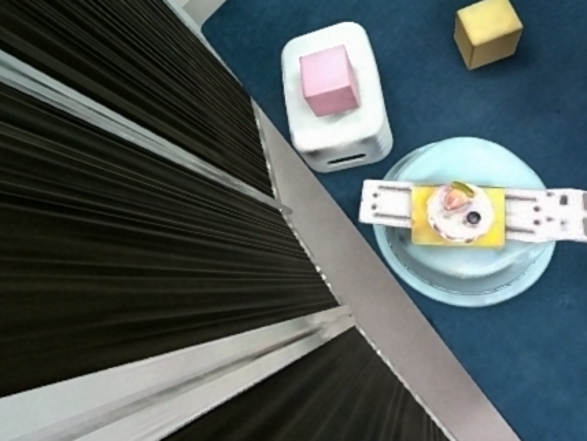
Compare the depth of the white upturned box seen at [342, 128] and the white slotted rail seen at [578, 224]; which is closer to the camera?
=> The white slotted rail.
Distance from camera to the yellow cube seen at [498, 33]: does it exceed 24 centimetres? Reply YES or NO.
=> YES.
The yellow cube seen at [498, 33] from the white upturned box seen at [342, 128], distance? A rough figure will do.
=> 27 centimetres.
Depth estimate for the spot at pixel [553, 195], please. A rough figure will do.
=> 42 centimetres.
